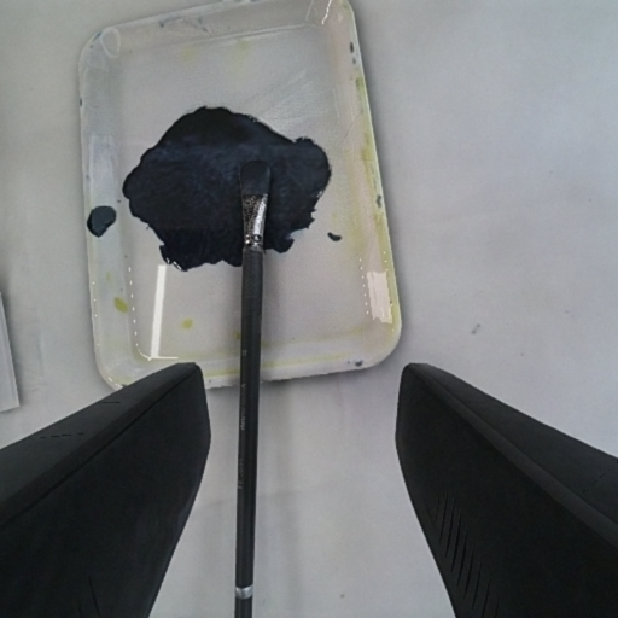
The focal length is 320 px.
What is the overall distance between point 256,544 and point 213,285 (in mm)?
166

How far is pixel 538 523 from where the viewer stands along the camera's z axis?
2.9 cm

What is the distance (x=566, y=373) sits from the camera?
0.647ft

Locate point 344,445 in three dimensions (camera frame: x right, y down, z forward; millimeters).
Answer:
(22, 86, 203)

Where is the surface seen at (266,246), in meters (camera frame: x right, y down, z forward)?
(-0.029, -0.041, 0.215)

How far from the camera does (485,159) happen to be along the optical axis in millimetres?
213

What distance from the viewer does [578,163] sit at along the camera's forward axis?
208mm

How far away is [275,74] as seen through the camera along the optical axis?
0.227 metres

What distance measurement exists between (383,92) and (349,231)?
0.331 ft

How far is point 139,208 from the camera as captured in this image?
0.224 metres

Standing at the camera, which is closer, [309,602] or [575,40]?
[309,602]

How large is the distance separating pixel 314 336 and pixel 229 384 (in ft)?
0.199

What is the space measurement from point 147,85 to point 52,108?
7.5 centimetres

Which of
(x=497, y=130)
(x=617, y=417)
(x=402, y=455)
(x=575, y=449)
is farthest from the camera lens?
(x=497, y=130)

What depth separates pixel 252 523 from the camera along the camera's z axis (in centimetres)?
17.4

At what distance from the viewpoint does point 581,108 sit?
211mm

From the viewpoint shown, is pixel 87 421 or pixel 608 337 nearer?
pixel 87 421
